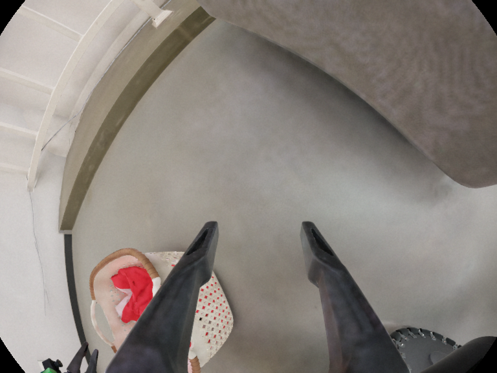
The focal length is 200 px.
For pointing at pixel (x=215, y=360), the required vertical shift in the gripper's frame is down.
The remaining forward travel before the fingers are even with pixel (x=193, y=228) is 21.3 centimeters.
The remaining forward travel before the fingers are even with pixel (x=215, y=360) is 1.7 centimeters.
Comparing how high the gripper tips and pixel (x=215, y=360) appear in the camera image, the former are higher.
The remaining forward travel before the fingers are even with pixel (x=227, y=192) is 23.1 centimeters.
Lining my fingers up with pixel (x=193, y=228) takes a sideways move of 12.2 centimeters to the left.
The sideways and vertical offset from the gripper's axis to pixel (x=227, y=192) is 5.3 centimeters to the left and 12.3 centimeters down.
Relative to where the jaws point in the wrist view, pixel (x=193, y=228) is 19.9 centimeters down.
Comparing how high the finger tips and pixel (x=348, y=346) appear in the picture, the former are higher.
